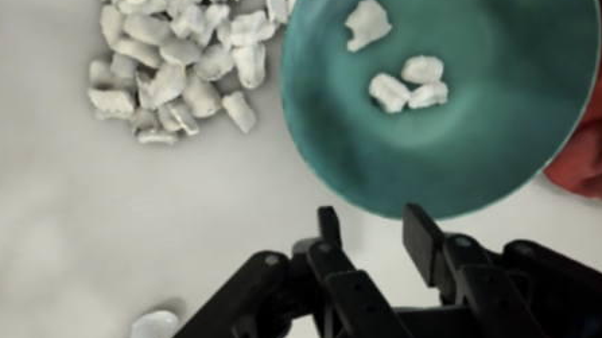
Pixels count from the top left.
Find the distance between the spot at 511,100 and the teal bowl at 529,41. 3.8 centimeters
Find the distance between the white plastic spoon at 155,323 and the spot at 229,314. 28.8 centimeters
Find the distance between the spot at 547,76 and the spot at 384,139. 10.8 centimeters
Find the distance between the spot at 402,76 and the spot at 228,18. 12.4 centimeters
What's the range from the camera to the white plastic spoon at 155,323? 33.6 centimeters
